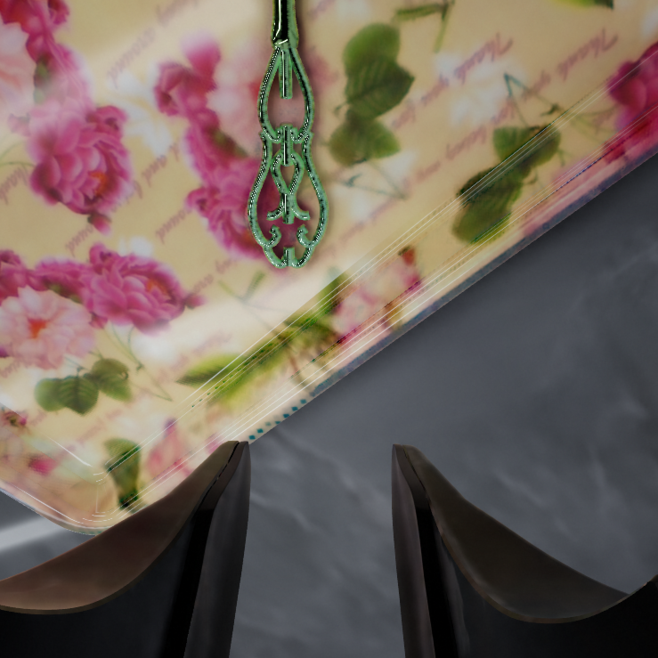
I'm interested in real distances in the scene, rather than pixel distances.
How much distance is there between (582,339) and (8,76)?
0.615 feet

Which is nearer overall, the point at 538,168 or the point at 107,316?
the point at 538,168

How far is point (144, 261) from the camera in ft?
0.676

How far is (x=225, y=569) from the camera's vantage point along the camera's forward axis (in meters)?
0.129

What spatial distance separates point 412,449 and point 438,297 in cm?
6.9

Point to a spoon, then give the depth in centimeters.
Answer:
(288, 204), 19.2 centimeters

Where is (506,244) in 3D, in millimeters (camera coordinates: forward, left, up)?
(188, -49, 23)

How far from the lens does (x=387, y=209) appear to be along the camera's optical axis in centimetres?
19.6

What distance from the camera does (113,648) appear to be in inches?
2.72

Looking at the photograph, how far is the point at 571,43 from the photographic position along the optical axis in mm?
171

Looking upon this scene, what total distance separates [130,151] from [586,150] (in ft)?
0.398

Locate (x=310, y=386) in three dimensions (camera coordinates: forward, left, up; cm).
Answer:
(21.7, 0.6, -1.8)

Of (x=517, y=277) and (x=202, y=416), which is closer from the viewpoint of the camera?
(x=517, y=277)

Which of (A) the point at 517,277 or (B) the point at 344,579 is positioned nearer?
(A) the point at 517,277

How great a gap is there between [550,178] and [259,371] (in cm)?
10.7

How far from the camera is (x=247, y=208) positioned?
19.3 centimetres

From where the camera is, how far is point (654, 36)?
0.170 metres

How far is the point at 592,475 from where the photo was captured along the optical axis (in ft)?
0.859
